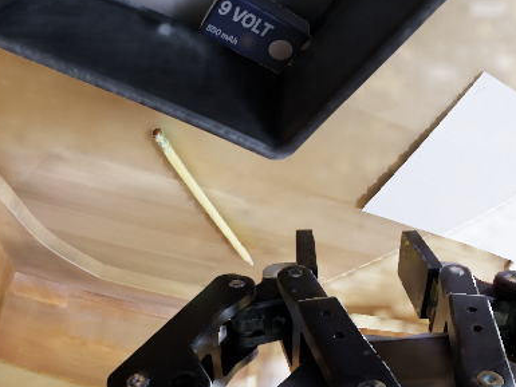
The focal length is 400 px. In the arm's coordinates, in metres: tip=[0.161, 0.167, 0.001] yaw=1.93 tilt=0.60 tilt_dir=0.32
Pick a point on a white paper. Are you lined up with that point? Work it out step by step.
White paper: at (503, 150)
Where the gripper would land, going straight down: (343, 112)
Error right in the picture: about 0.112 m
Error up in the picture: about -0.021 m
Picture right, in the arm's axes = (cos(yaw), sin(yaw)) = (cos(1.93), sin(1.93)) = (-0.352, 0.936)
Picture up, in the arm's axes = (-sin(yaw), cos(yaw)) = (-0.936, -0.352)
Move = error right * picture right + error up * picture up = 0.112 * (-0.352, 0.936) + (-0.021) * (-0.936, -0.352) = (-0.020, 0.112) m
New position = tip + move = (0.161, 0.167) + (-0.020, 0.112) = (0.141, 0.279) m
Length of the move = sqrt((-0.020)^2 + 0.112^2) = 0.114 m
Lined up (within 0.02 m)? 0.114 >= 0.02, so no
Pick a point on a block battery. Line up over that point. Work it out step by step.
Block battery: at (266, 23)
Where the gripper would land, going straight down: (343, 112)
Error right in the picture: about -0.040 m
Error up in the picture: about 0.066 m
Picture right, in the arm's axes = (cos(yaw), sin(yaw)) = (cos(1.93), sin(1.93)) = (-0.352, 0.936)
Picture up, in the arm's axes = (-sin(yaw), cos(yaw)) = (-0.936, -0.352)
Move = error right * picture right + error up * picture up = -0.040 * (-0.352, 0.936) + 0.066 * (-0.936, -0.352) = (-0.048, -0.061) m
New position = tip + move = (0.161, 0.167) + (-0.048, -0.061) = (0.113, 0.106) m
Length of the move = sqrt((-0.048)^2 + (-0.061)^2) = 0.078 m
Lined up to begin with (within 0.02 m)? 0.078 >= 0.02, so no
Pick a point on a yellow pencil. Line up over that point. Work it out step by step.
Yellow pencil: at (219, 220)
Where the gripper would land, going straight down: (343, 112)
Error right in the picture: about -0.087 m
Error up in the picture: about -0.103 m
Picture right, in the arm's axes = (cos(yaw), sin(yaw)) = (cos(1.93), sin(1.93)) = (-0.352, 0.936)
Picture up, in the arm's axes = (-sin(yaw), cos(yaw)) = (-0.936, -0.352)
Move = error right * picture right + error up * picture up = -0.087 * (-0.352, 0.936) + (-0.103) * (-0.936, -0.352) = (0.127, -0.045) m
New position = tip + move = (0.161, 0.167) + (0.127, -0.045) = (0.288, 0.122) m
Length of the move = sqrt(0.127^2 + (-0.045)^2) = 0.135 m
Lined up to begin with (within 0.02 m)? 0.135 >= 0.02, so no
